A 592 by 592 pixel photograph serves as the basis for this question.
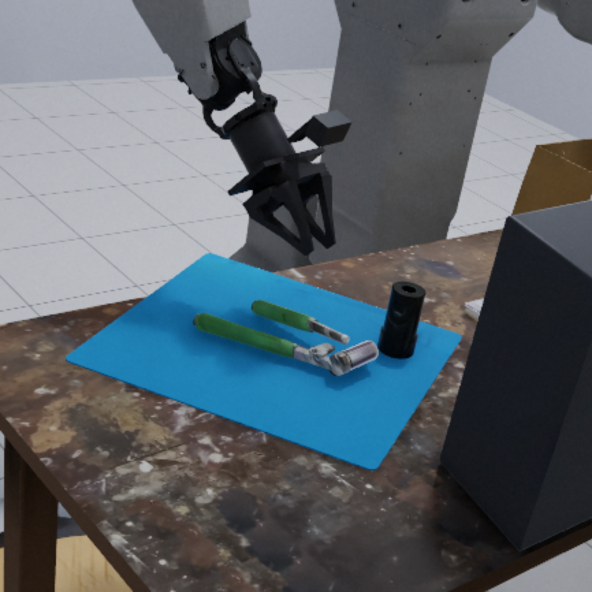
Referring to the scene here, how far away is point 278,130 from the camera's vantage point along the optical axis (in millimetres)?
1185

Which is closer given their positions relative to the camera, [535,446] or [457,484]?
[535,446]

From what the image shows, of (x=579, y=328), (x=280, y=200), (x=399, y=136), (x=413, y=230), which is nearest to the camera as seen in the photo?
(x=579, y=328)

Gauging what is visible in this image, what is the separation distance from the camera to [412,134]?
1.628 m

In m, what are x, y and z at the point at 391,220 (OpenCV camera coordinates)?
(0.149, -0.117, 1.687)

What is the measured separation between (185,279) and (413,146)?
48.6 cm

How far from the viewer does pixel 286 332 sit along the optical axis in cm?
124.9

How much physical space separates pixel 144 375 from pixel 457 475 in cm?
33.9

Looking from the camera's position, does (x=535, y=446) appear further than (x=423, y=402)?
No

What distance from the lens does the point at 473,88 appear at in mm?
1663

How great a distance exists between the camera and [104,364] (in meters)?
1.133

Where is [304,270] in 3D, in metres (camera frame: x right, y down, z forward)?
(0.011, -0.033, 1.410)

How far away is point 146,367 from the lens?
114.0cm

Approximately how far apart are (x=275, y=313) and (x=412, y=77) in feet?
1.671

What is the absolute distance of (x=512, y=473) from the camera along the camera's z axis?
95.5 cm

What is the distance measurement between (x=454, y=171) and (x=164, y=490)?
3.024ft

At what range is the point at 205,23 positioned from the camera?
1.140 m
